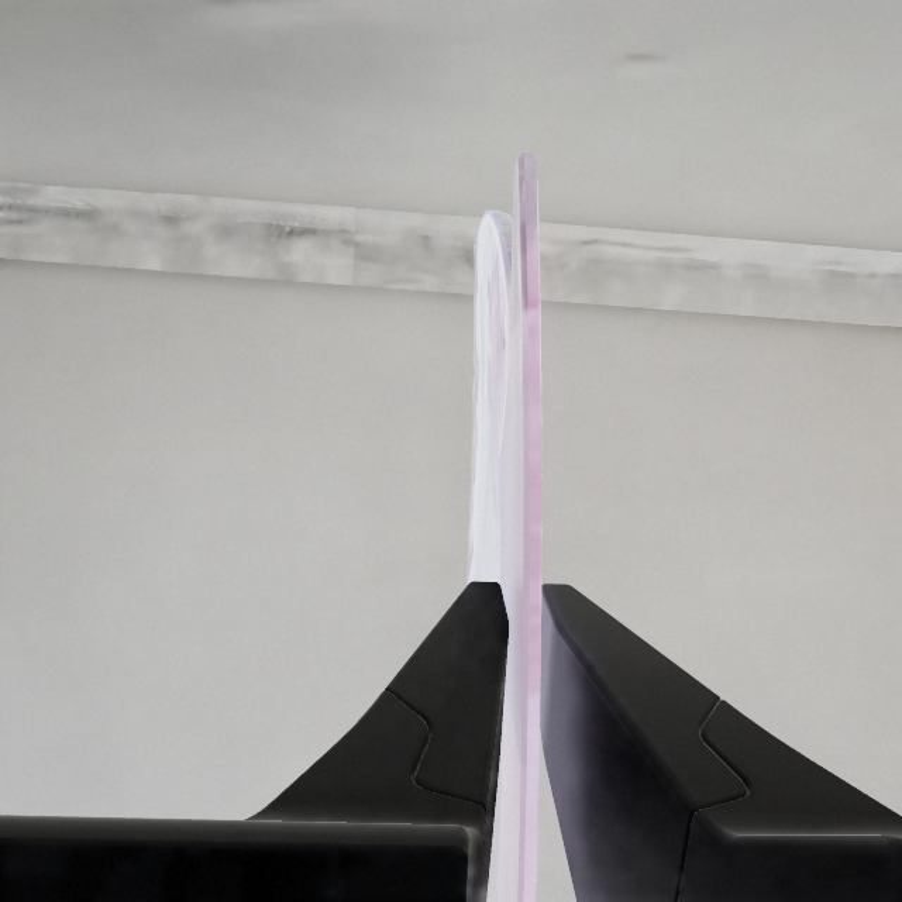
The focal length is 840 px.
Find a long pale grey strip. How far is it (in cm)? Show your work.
Location: (620, 265)
Endpoints: (629, 306), (635, 229)
Size in the image = √((635 − 629)² + (306 − 229)²) = 77 px
Real size ≈ 2.9 cm
Distance from the camera = focal length × real size ÷ size in the image = 840 × 2.9 ÷ 77 = 31.6 cm
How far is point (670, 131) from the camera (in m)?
0.240
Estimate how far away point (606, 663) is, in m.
0.084
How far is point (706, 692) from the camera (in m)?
0.078
